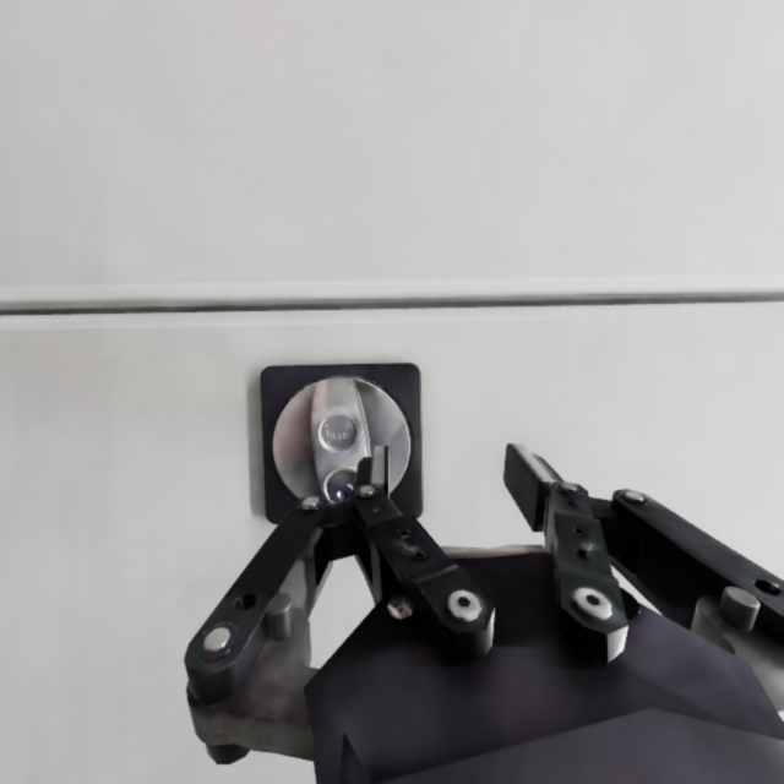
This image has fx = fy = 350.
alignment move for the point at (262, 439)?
Left 9.6 cm, up 0.2 cm

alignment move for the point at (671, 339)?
Right 13.2 cm, up 5.2 cm

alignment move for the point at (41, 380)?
Left 21.5 cm, up 3.3 cm

